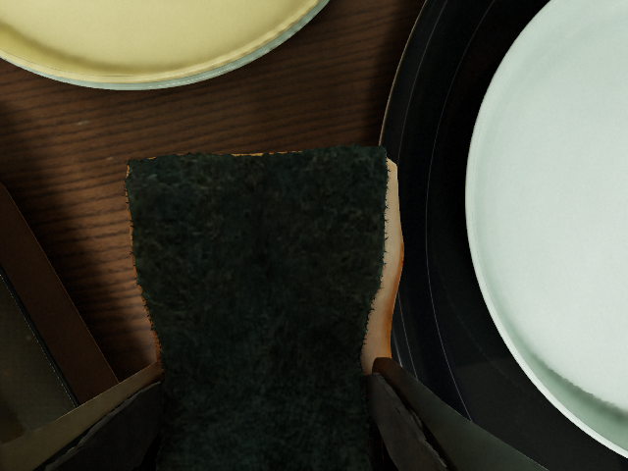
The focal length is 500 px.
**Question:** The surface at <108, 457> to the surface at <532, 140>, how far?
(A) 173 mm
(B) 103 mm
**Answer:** A

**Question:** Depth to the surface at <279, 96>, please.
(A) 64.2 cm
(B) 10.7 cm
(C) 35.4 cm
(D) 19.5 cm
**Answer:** D

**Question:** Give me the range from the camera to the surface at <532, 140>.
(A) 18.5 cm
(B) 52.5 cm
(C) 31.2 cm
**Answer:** A

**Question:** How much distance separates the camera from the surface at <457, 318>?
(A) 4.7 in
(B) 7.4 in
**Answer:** B

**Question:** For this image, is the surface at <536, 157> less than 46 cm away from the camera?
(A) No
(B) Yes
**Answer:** B

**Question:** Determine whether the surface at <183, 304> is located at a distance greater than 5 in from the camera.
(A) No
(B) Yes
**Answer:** A

